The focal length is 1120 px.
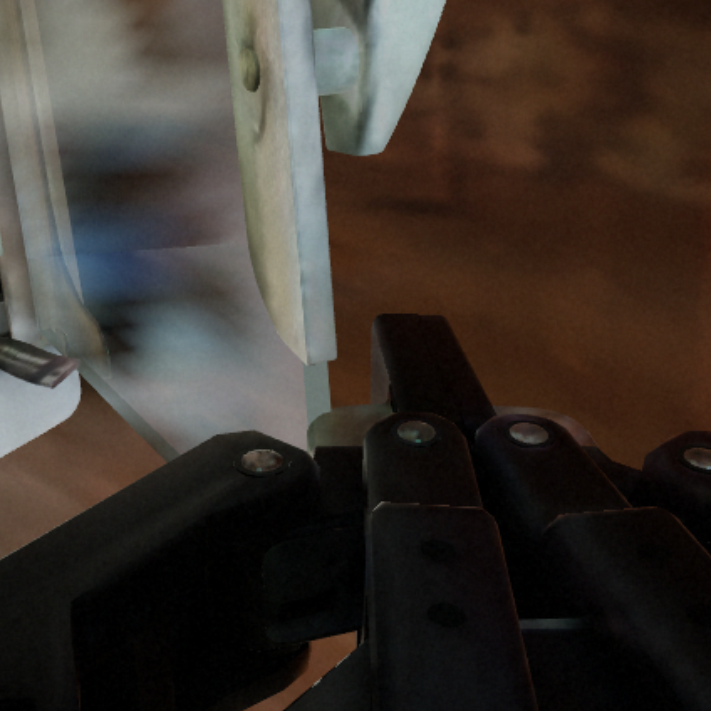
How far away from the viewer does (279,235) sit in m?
0.137

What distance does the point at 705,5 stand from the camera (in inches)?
7.83

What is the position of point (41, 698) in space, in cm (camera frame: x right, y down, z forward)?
(-2.4, 2.6, 8.5)

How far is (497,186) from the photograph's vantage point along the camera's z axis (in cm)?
23.5

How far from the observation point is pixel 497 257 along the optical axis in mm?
241

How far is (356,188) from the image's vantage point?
0.258 meters

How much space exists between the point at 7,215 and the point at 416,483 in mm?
202

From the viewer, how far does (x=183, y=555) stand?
0.349 feet

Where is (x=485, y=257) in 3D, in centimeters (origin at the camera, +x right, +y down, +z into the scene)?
(2.8, -2.1, 24.3)

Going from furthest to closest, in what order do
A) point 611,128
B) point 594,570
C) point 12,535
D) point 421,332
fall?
1. point 12,535
2. point 611,128
3. point 421,332
4. point 594,570

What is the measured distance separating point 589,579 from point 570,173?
0.138 meters

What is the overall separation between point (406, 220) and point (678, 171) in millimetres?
64

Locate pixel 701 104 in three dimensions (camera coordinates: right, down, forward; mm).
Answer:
(62, -45, 205)

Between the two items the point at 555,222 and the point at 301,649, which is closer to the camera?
the point at 301,649

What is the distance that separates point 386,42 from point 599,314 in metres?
0.109

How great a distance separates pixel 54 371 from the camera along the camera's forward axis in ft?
0.849

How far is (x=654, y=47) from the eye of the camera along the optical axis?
20.6 cm

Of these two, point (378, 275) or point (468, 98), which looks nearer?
point (468, 98)

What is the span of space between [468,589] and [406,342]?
0.067 metres

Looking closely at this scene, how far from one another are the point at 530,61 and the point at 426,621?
0.515 feet

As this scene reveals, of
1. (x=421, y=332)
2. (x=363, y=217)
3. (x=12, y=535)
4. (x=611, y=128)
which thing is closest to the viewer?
(x=421, y=332)

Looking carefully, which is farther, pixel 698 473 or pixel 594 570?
pixel 698 473

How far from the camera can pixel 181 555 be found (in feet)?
0.348
